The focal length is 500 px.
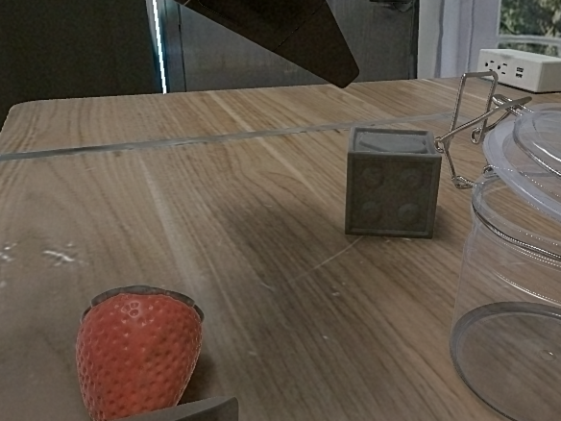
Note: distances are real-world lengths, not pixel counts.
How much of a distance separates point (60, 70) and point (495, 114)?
1.49 metres

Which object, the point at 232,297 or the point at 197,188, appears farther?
the point at 197,188

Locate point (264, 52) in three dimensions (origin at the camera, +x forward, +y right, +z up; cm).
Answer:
(192.0, -5.3, 59.7)

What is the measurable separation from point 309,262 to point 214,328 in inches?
2.76

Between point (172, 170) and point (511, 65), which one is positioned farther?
point (511, 65)

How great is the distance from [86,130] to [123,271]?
28.7 cm

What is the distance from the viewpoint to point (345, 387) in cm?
19.4

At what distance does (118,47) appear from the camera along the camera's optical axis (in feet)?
5.63

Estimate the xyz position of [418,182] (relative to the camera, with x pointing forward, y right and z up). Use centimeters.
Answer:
(28.5, 8.1, 1.7)

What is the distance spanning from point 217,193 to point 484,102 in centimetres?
43.9

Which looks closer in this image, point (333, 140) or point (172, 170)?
point (172, 170)

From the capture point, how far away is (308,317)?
235mm

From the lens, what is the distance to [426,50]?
997mm

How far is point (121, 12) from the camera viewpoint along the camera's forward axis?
5.506 ft

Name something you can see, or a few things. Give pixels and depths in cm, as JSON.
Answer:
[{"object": "dark grey block", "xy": [378, 188], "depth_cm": 29.3}, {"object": "white box", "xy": [510, 71], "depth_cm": 72.8}, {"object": "red strawberry", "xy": [121, 377], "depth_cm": 17.1}]

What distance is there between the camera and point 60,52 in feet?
5.49

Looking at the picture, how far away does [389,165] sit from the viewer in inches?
11.26

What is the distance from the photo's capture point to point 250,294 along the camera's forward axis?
255 mm
